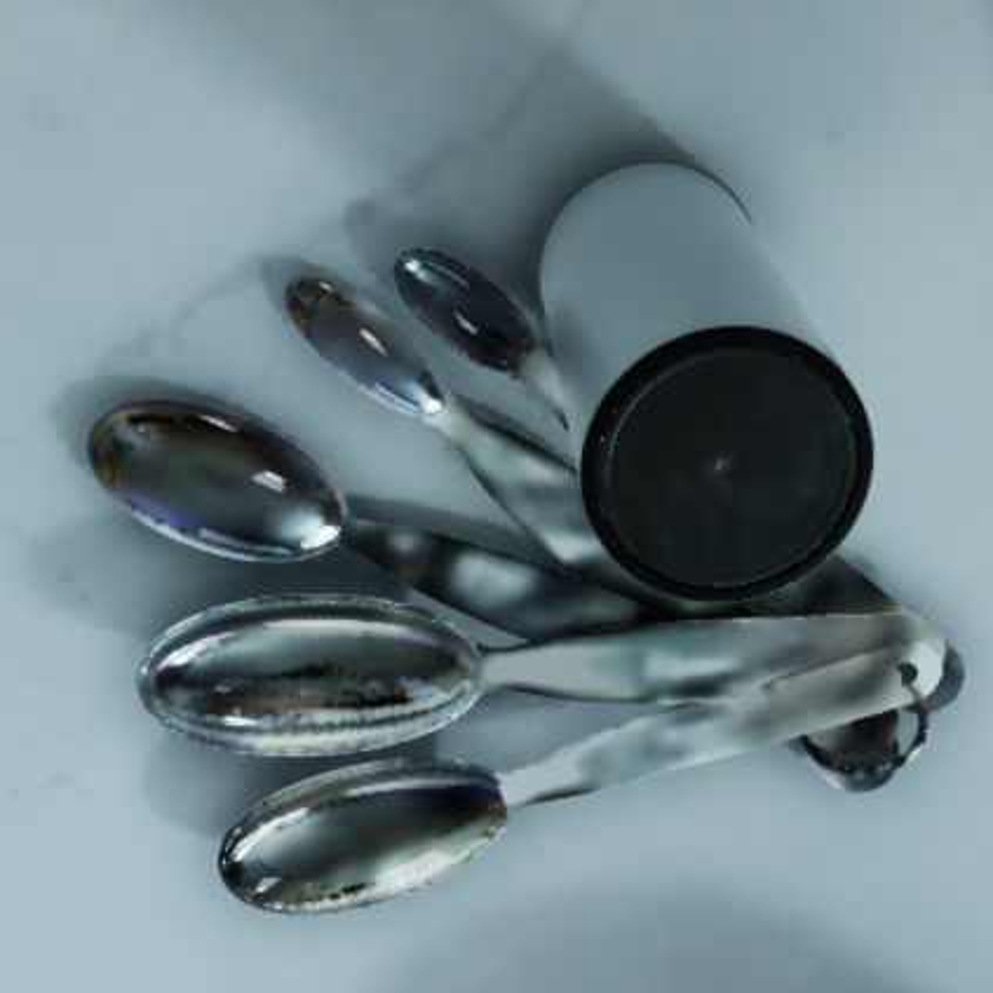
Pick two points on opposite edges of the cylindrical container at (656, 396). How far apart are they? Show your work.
Actual size ≈ 3.0 cm
Opposite edges: (570, 439), (811, 319)
Apparent size = √((811 − 570)² + (439 − 319)²) = 269 px
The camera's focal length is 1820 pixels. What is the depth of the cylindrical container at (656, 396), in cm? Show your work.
Depth = focal length × actual size / apparent size = 1820 × 3.0 / 269 = 20.3 cm
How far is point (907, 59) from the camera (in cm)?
25.6
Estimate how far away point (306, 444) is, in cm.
27.9
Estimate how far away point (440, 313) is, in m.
0.267
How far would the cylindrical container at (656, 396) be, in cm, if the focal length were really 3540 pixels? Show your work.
Depth = focal length × actual size / apparent size = 3540 × 3.0 / 269 = 39.5 cm
